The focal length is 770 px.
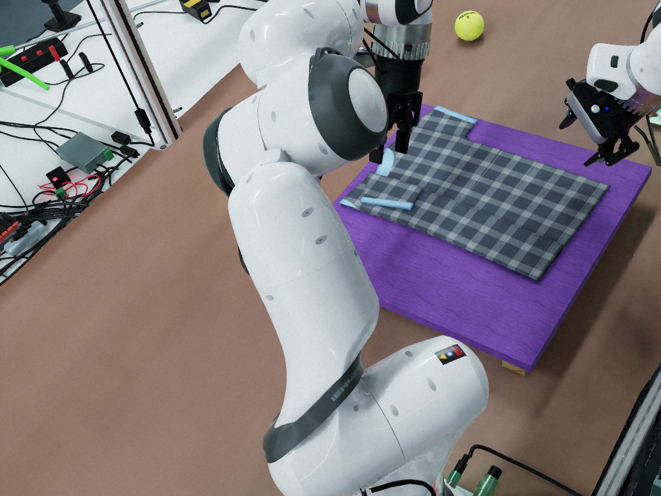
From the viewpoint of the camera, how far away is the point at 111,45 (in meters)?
2.188

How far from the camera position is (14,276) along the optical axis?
5.328ft

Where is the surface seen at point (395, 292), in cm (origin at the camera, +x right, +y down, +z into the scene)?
(10.9, 7.6, 130.6)

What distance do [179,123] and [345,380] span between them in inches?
48.13

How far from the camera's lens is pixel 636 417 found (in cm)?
116.9

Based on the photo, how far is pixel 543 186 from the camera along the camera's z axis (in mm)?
1395

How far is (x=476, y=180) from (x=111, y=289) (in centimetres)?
74.4

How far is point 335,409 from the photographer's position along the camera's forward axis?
0.767m

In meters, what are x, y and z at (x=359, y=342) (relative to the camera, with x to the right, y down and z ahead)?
(0.029, 0.094, 0.770)

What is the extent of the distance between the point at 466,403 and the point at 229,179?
0.344 metres

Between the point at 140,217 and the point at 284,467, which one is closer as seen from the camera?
the point at 284,467

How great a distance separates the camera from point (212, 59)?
80.37 inches

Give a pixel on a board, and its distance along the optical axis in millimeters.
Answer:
(425, 262), 1338 millimeters

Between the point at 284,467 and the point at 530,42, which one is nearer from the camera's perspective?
the point at 284,467

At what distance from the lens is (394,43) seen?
1192mm

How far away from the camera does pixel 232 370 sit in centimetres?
135.6

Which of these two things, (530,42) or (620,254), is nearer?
(620,254)

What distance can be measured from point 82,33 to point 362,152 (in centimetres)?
174.6
